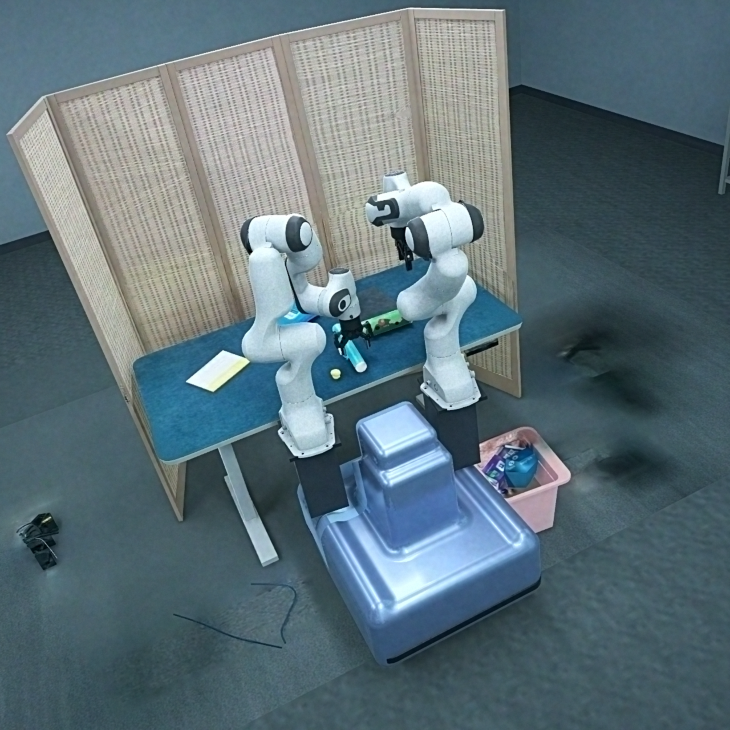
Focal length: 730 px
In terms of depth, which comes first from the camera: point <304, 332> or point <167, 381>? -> point <304, 332>
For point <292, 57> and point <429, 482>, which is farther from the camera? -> point <292, 57>
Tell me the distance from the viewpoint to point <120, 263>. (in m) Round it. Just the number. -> 2.9
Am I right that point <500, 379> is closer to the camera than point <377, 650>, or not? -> no
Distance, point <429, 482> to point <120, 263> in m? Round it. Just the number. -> 1.6
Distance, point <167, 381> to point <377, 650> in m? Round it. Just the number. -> 1.2
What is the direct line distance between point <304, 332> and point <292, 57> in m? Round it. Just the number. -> 1.3
